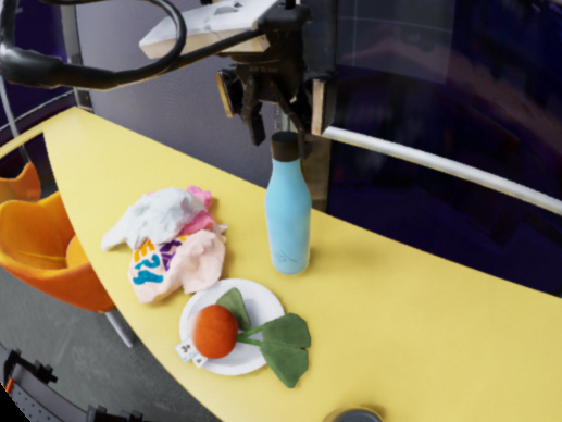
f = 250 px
Width of the light blue bottle at column 281, row 207 please. (in mm)
65
